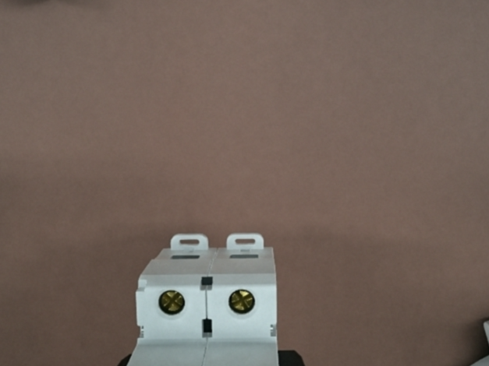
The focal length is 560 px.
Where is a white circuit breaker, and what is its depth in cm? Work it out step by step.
Pixel: (203, 292)
Edge pixels: (137, 320), (276, 320)
Span in pixels = 276 - 137 = 139 px
Real span ≈ 3.6 cm
Distance = focal length * real span / span in pixels = 560 * 3.6 / 139 = 14.5 cm
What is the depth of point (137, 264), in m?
0.236
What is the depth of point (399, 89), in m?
0.228
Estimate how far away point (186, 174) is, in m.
0.231
